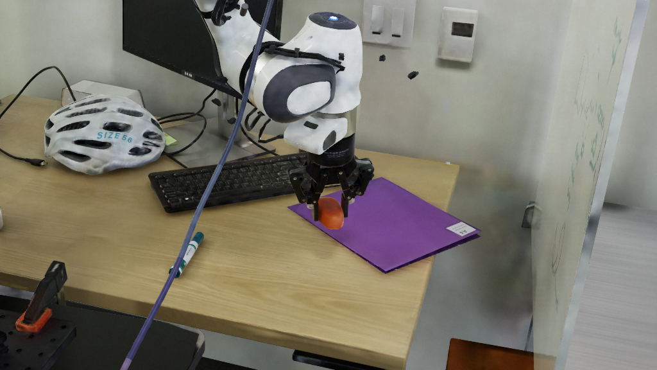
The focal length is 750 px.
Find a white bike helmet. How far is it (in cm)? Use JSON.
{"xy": [105, 137], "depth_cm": 151.3}
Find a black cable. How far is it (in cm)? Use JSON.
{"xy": [177, 119], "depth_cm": 176.6}
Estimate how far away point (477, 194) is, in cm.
179.1
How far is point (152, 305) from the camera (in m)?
1.146
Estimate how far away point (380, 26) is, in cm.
168.4
